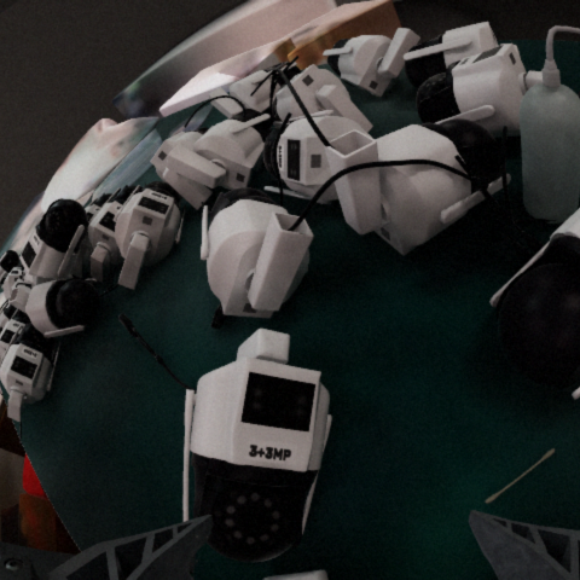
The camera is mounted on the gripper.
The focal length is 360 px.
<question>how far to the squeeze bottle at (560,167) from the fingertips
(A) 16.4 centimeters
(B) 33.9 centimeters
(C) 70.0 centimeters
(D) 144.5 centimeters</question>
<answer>B</answer>
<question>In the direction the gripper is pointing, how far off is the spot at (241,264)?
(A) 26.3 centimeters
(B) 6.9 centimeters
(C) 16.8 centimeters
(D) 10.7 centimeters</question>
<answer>A</answer>
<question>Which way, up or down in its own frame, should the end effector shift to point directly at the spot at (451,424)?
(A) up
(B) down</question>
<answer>B</answer>
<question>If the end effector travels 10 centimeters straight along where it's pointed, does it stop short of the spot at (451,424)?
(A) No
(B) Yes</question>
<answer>B</answer>
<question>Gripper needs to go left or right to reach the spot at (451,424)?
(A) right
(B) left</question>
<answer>A</answer>
